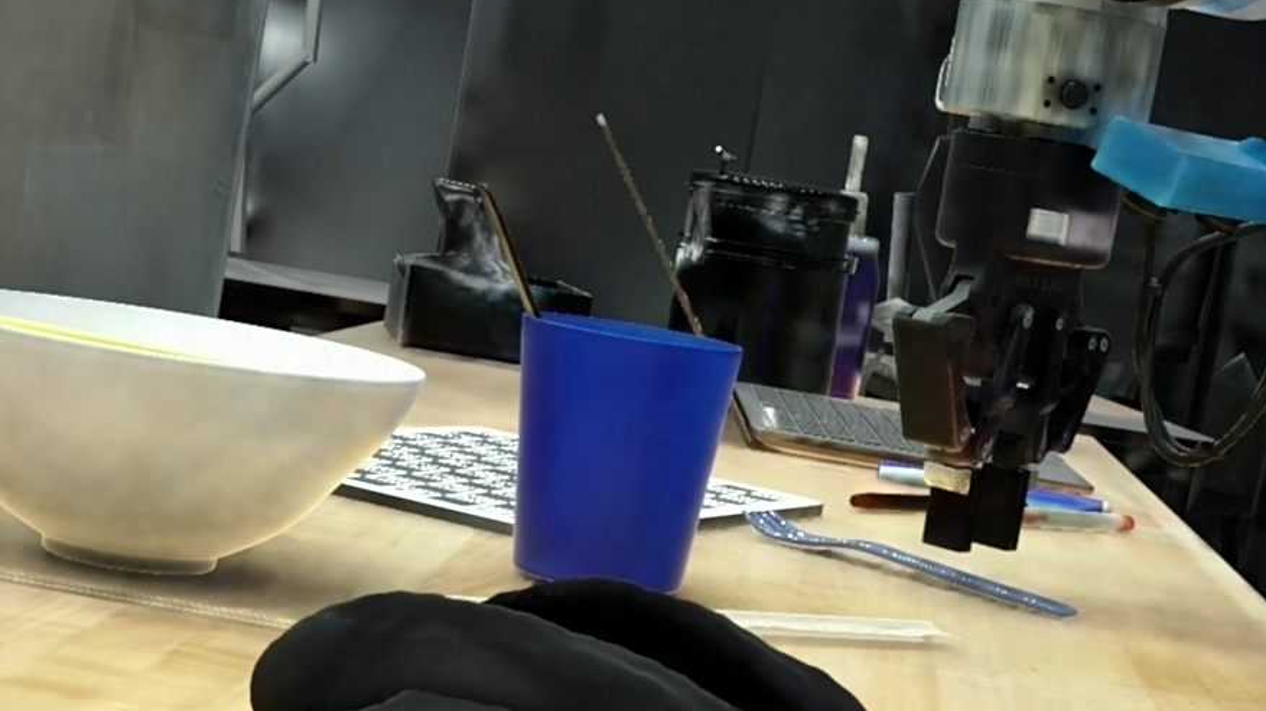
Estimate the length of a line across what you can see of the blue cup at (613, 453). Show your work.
Physical span: about 7.2 cm
Edges: (518, 443), (712, 464)
Span in the image = sqrt((712 - 518)^2 + (464 - 443)^2) = 195 px
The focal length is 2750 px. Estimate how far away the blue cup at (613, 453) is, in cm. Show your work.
Depth = focal length * physical span / span in the image = 2750 * 7.2 / 195 = 101.5 cm
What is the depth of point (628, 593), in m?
0.572
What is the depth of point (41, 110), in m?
1.763
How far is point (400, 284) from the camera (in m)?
2.056
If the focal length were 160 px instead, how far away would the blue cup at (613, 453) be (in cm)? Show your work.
Depth = focal length * physical span / span in the image = 160 * 7.2 / 195 = 5.9 cm
